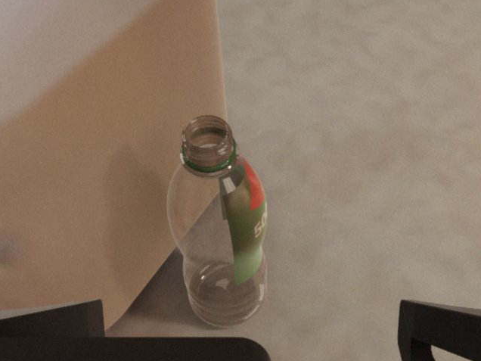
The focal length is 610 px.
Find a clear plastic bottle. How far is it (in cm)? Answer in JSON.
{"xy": [221, 204], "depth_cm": 34.4}
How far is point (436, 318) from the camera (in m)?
0.149
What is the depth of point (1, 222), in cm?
32.8
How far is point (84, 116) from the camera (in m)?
0.324
